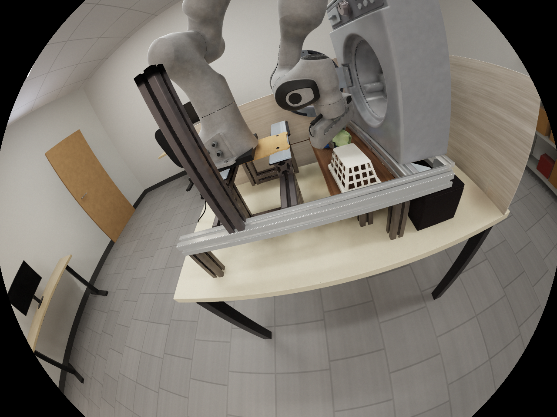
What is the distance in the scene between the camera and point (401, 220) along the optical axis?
40.0 centimetres

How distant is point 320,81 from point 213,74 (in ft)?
0.850

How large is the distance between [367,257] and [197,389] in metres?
1.335

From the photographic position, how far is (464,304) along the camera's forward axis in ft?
2.207

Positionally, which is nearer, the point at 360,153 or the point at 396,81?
the point at 396,81

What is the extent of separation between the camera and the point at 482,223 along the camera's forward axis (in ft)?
1.127

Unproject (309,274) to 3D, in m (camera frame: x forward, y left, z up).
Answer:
(0.464, -0.077, -0.164)

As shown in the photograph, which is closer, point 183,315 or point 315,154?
point 315,154

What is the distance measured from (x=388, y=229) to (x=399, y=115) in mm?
281

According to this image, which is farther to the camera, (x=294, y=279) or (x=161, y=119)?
(x=294, y=279)

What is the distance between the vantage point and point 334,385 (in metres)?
0.685

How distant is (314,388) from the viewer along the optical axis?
2.310 feet

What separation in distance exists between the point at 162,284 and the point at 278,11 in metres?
2.093

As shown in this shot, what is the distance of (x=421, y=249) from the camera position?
0.391 meters

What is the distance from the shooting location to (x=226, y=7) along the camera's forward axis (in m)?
0.268

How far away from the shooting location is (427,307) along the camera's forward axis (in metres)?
0.792

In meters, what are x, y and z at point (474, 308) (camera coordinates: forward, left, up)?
(0.618, -1.151, -0.585)
